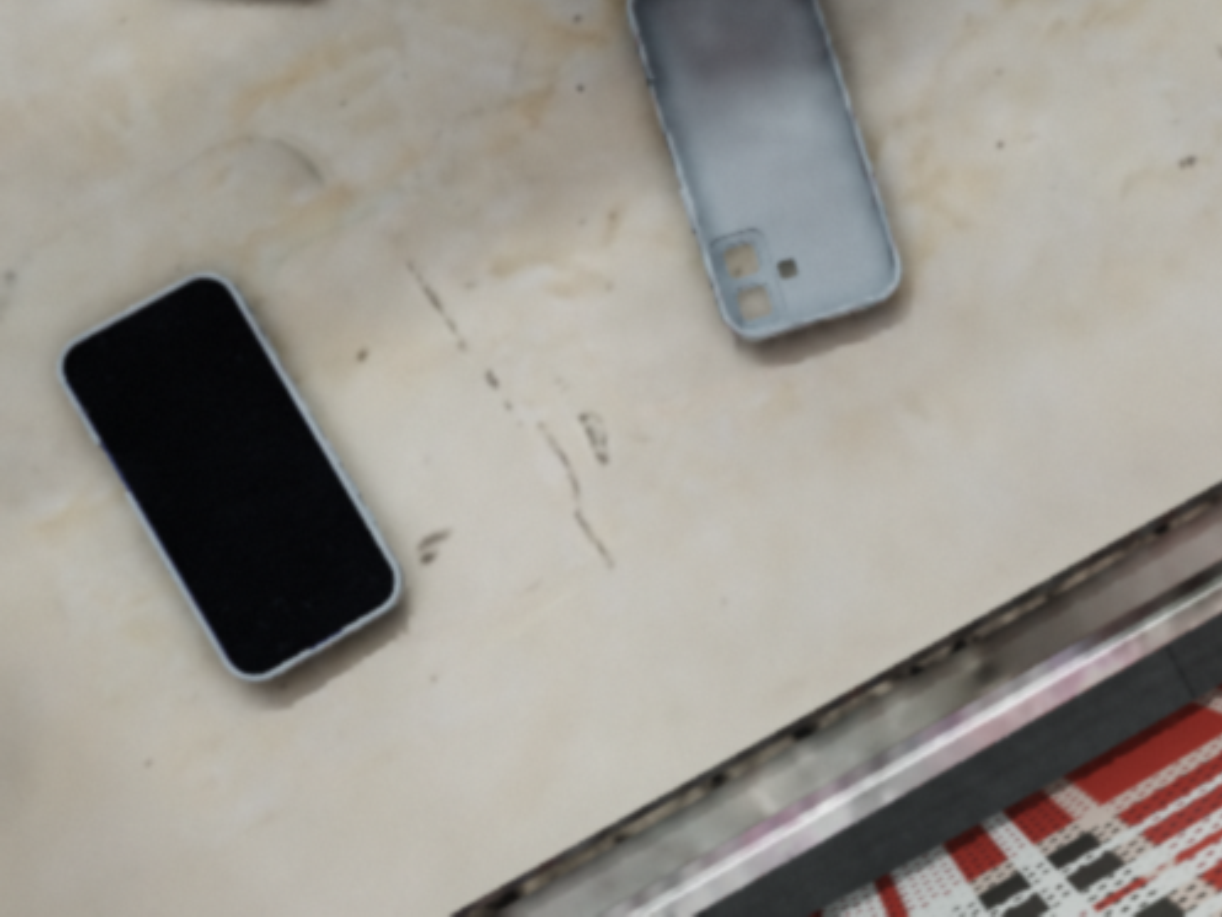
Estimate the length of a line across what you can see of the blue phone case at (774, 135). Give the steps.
True span ≈ 7.6 cm
Edges: (674, 167), (852, 112)
Span in the image = √((852 - 674)² + (167 - 112)²) = 186 px
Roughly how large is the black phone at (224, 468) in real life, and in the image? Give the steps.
True span ≈ 14.6 cm
Edges: (133, 312), (325, 641)
Span in the image = √((325 - 133)² + (641 - 312)²) = 381 px
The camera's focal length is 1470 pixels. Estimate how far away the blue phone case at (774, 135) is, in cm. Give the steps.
Distance = focal length × true span / span in the image = 1470 × 7.6 / 186 = 60.1 cm
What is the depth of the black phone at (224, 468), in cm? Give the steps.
Distance = focal length × true span / span in the image = 1470 × 14.6 / 381 = 56.3 cm
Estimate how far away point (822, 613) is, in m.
0.58
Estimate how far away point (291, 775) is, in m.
0.57
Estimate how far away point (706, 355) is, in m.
0.58
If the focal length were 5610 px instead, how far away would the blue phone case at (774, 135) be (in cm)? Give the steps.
Distance = focal length × true span / span in the image = 5610 × 7.6 / 186 = 229.2 cm
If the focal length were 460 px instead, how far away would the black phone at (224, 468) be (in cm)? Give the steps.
Distance = focal length × true span / span in the image = 460 × 14.6 / 381 = 17.6 cm
